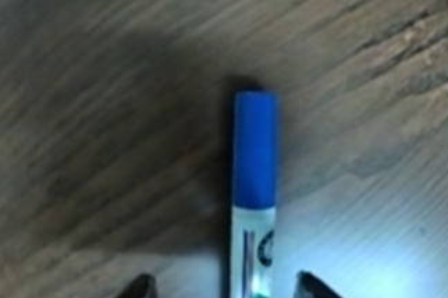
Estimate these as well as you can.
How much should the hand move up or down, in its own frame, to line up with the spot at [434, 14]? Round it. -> Up by 9 cm
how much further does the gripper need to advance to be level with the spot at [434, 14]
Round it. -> ~6 cm
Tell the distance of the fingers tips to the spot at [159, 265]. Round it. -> ~4 cm
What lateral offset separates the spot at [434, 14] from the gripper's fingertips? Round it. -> Right by 10 cm
